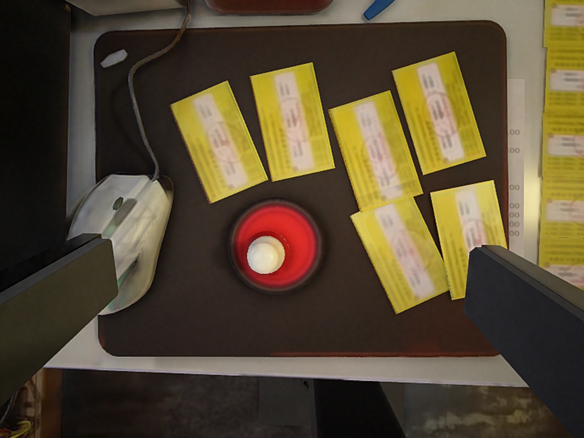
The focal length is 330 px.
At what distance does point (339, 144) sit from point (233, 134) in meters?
0.09

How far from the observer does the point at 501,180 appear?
0.28m

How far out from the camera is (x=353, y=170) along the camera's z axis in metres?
0.28

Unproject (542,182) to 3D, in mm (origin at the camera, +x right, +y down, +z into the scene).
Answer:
(208, -31, 276)

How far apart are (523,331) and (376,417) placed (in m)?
0.69

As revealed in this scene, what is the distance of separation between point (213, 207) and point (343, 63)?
0.16m

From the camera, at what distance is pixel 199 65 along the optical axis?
0.924 feet

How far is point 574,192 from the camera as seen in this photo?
0.28 metres

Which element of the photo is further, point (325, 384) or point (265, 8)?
point (325, 384)

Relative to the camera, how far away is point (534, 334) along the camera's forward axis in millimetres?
54

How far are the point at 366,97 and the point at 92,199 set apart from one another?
0.24 m

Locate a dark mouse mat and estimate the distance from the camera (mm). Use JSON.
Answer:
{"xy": [189, 289], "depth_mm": 282}

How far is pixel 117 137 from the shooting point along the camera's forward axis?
28.4 centimetres

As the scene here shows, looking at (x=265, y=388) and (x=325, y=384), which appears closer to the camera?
(x=325, y=384)

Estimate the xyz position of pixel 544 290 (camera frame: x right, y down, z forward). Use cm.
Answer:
(4.0, 1.1, 5.3)

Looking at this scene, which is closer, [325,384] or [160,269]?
[160,269]

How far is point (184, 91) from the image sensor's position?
282 mm

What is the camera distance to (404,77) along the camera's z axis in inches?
10.86
